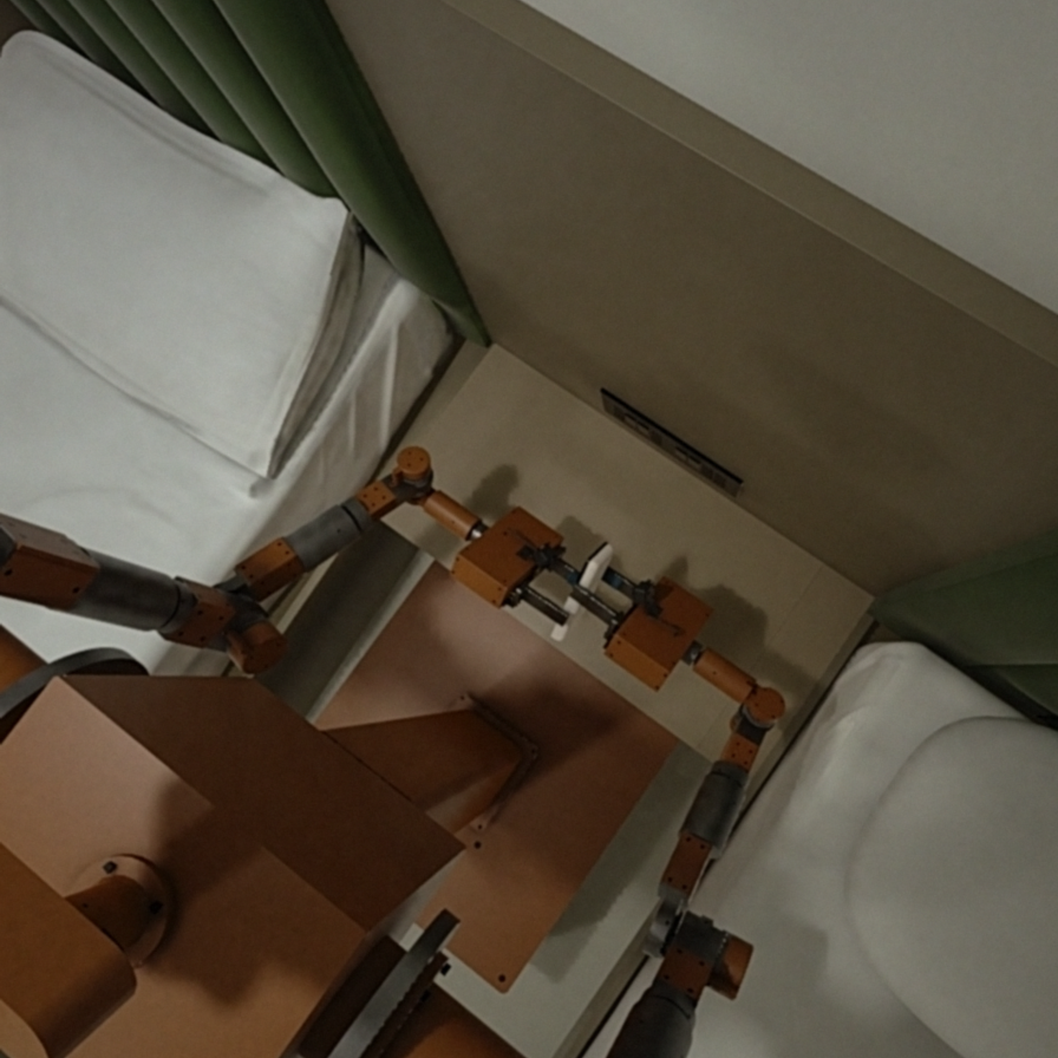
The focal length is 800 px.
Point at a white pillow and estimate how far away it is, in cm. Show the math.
Position in the image: (138, 298)
Edge pixels: (81, 361), (207, 137)
Size in the image = √((207 - 81)² + (361 - 137)²) = 257 px
Real size ≈ 40.2 cm
Distance = focal length · real size / size in the image = 800 · 40.2 / 257 = 125.1 cm
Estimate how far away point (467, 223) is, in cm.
100.2
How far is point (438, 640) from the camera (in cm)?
147.5
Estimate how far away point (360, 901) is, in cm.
51.9
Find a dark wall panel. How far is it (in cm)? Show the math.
Position in the image: (659, 438)
Edge pixels: (601, 397), (739, 489)
Size in the image = √((739 - 601)² + (489 - 397)²) = 166 px
Real size ≈ 26.9 cm
Distance = focal length · real size / size in the image = 800 · 26.9 / 166 = 129.6 cm
